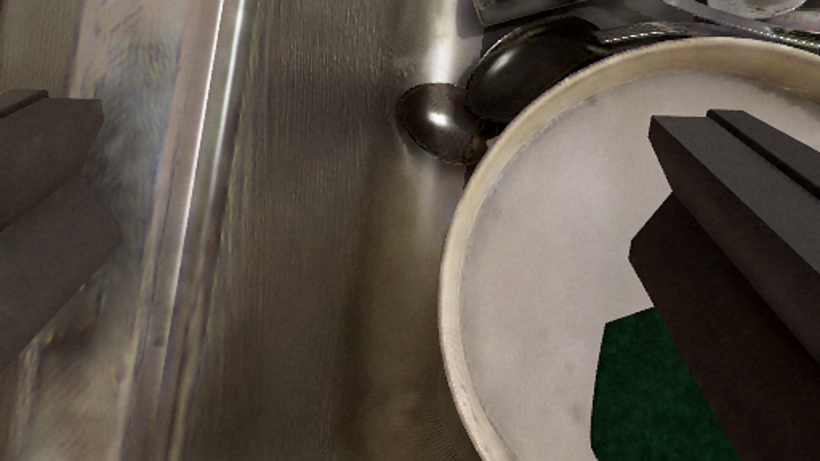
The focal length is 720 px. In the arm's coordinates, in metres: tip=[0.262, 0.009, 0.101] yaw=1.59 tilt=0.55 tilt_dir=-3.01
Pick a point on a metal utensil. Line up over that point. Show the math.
Metal utensil: pixel (807, 40)
Where the gripper would land: (435, 261)
Error right in the image ~ 0.144 m
Error up in the image ~ 0.088 m
Image right, in the arm's axes = (cos(yaw), sin(yaw)) = (cos(1.59), sin(1.59)) = (-0.019, 1.000)
Image up, in the arm's axes = (-sin(yaw), cos(yaw)) = (-1.000, -0.019)
Move = error right * image right + error up * image up = 0.144 * (-0.019, 1.000) + 0.088 * (-1.000, -0.019) = (-0.091, 0.142) m
Goal = tip + move = (0.262, 0.009) + (-0.091, 0.142) = (0.171, 0.151) m
Distance to move = sqrt((-0.091)**2 + 0.142**2) = 0.169 m
Lined up to begin with (within 0.02 m)? 0.169 >= 0.02, so no
